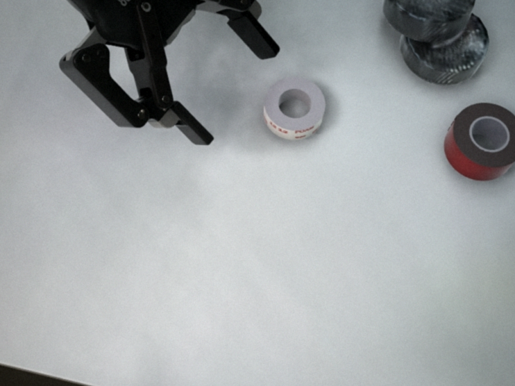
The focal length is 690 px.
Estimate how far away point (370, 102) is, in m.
0.539
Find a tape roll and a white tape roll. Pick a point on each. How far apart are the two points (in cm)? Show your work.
Tape roll: at (499, 161), depth: about 49.2 cm
White tape roll: at (288, 91), depth: about 52.4 cm
Difference in the image plane: about 15.9 cm
Depth difference = 52.4 - 49.2 = 3.2 cm
Straight-line distance = sqrt(difference in the image plane^2 + depth difference^2) = sqrt(15.9^2 + 3.2^2) = 16.2 cm
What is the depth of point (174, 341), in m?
0.467
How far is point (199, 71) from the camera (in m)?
0.546
